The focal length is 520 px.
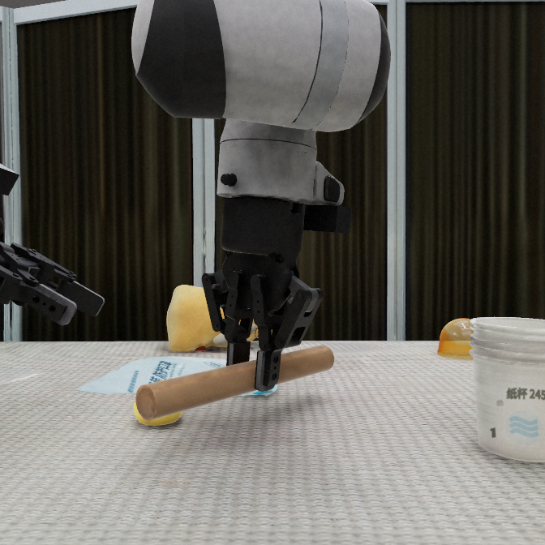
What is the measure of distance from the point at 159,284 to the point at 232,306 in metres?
0.62

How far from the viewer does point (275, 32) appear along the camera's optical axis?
1.059ft

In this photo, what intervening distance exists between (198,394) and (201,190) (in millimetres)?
677

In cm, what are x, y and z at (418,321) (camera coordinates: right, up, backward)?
(30.4, -10.3, -108.4)

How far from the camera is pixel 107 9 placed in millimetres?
1070

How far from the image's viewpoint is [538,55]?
42.50 inches

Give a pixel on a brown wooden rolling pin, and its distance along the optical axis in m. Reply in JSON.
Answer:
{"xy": [190, 390], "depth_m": 0.413}

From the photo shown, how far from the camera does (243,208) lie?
441mm

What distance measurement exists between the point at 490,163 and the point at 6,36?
1073 millimetres

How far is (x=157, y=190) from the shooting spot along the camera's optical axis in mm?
1062

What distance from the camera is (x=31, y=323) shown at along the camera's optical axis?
3.731 feet

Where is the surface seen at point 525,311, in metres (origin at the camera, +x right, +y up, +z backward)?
(0.528, -0.082, -1.091)

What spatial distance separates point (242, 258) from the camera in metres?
0.48

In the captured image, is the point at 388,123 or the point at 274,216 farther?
the point at 388,123

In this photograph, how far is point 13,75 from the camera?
3.687 ft

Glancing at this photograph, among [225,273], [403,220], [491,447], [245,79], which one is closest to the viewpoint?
[245,79]

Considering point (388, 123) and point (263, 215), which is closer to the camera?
point (263, 215)

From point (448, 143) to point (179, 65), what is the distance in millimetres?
883
